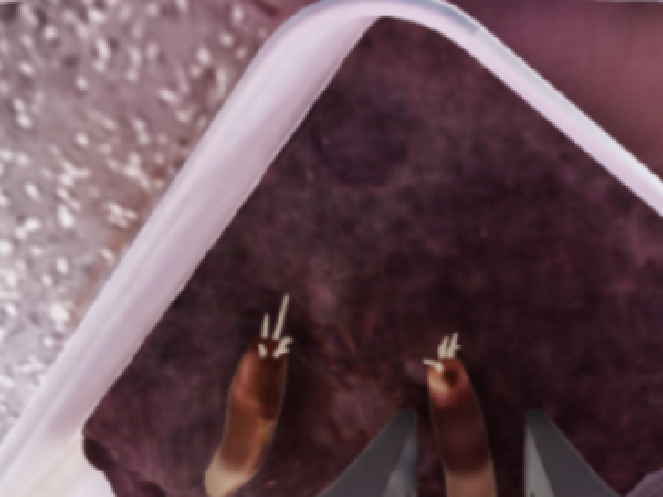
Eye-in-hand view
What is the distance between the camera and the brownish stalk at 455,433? 4.6 inches
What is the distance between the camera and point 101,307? 3.4 inches
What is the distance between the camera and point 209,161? 3.0 inches
